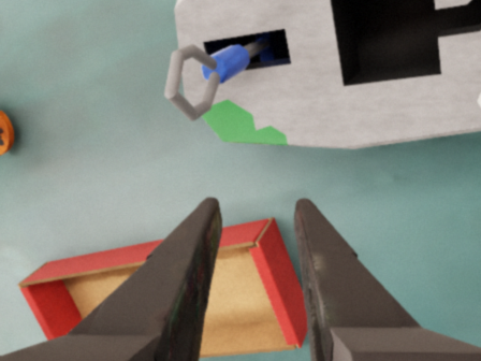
the blue climbing nut lateral offset from jaws ... 0.5in to the left
forward distance from fingertips along the approach axis to the blue climbing nut ... 2.2in
the surface at column 161, row 131 distance from lens ... 14.0in
side shift to align with the surface at column 162, row 28 ... 2.4in to the left
